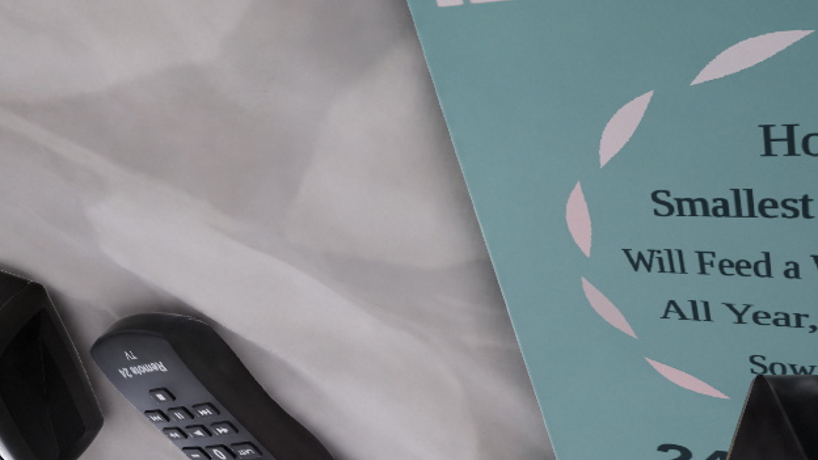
In image terms, is pixel [677, 135] left of the end effector?
no

How far does the hand need to go straight ahead to be even with pixel [677, 135]?
about 90 mm

